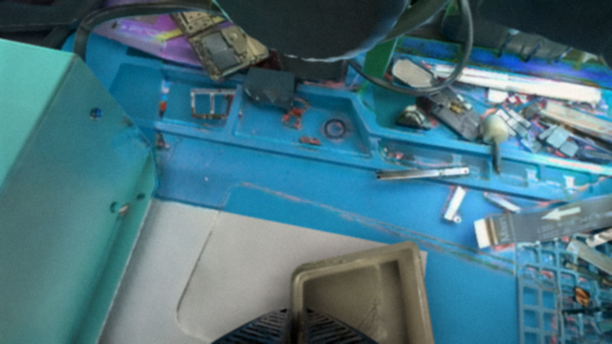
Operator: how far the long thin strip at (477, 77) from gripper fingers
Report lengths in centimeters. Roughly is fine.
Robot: approx. 17 centimeters
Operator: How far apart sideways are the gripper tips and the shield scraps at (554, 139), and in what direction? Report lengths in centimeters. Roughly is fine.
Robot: 14 centimeters right
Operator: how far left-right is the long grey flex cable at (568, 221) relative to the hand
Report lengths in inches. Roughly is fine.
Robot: 5 inches right
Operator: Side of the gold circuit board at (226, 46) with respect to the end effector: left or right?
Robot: left
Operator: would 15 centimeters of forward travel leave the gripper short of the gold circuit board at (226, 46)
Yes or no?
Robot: no
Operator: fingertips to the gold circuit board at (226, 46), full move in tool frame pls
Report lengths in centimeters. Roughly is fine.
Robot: 4 centimeters left, then 12 centimeters up, then 8 centimeters forward
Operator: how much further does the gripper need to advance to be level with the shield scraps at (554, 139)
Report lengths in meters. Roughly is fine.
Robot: approx. 0.06 meters
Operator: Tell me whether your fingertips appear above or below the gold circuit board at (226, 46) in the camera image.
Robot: below
